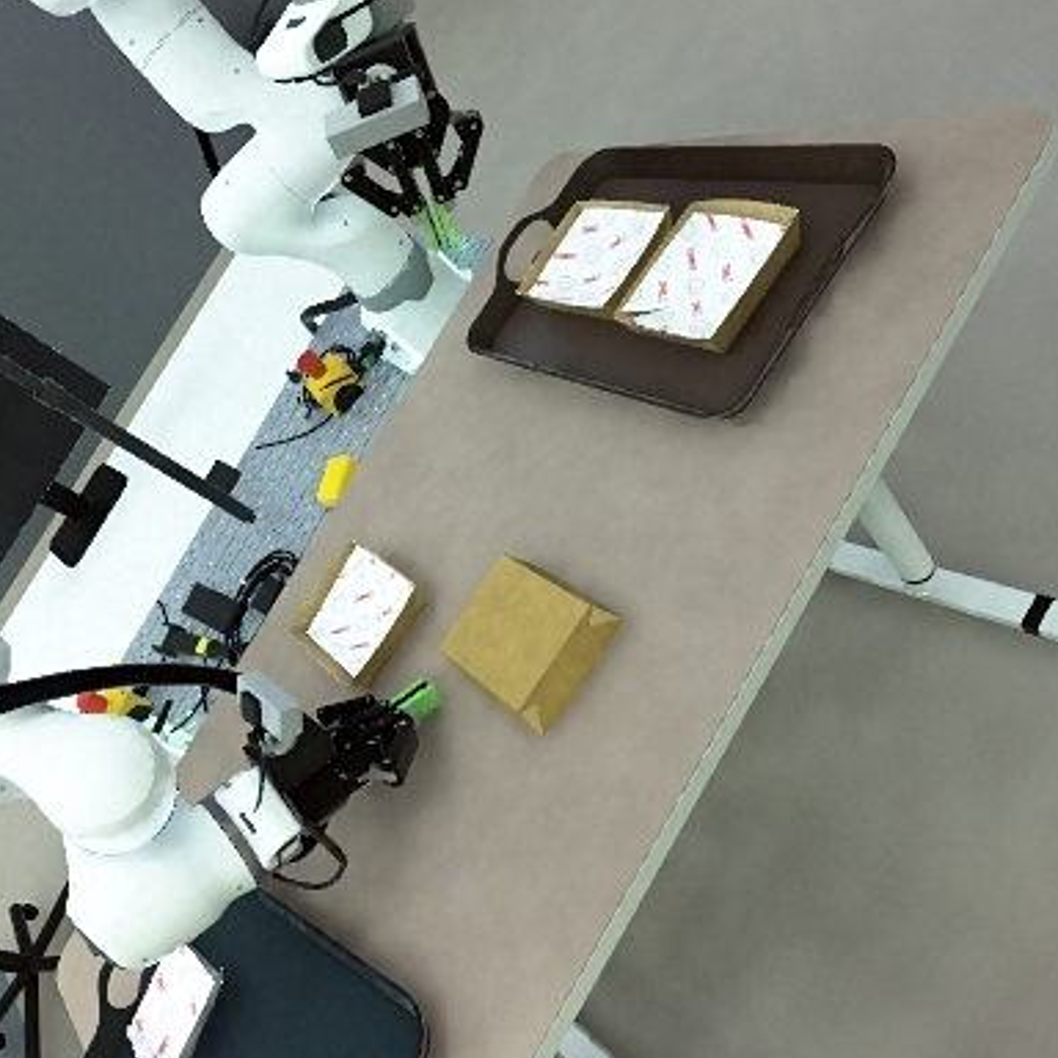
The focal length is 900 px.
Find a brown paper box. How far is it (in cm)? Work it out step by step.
Pixel: (544, 632)
Opposite edges: (488, 699), (567, 584)
Apparent size = √((567 - 488)² + (699 - 584)²) = 140 px
True size ≈ 12.5 cm
Depth = focal length · true size / apparent size = 900 · 12.5 / 140 = 80.4 cm
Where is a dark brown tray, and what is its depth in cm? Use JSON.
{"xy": [816, 172], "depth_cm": 84.2}
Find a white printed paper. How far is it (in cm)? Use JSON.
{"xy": [183, 1015], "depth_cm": 89.9}
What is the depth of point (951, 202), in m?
0.747
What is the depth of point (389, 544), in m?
1.032
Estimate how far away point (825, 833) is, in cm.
144.6
